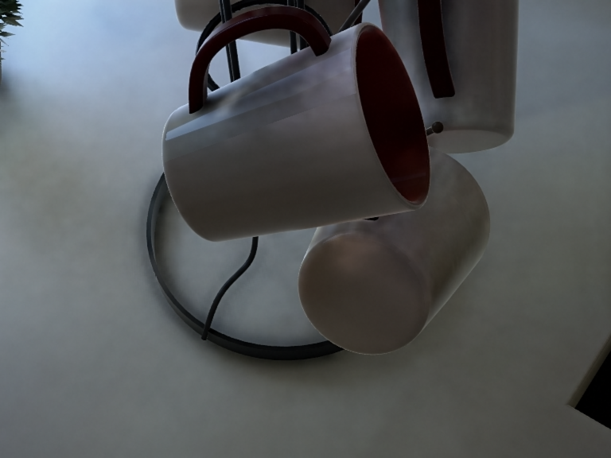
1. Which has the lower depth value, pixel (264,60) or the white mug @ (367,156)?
The white mug @ (367,156).
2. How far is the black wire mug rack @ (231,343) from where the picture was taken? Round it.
0.87 metres.
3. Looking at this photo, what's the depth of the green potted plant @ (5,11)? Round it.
0.95 metres.
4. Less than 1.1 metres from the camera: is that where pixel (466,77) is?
Yep.
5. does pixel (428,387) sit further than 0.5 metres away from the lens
Yep.
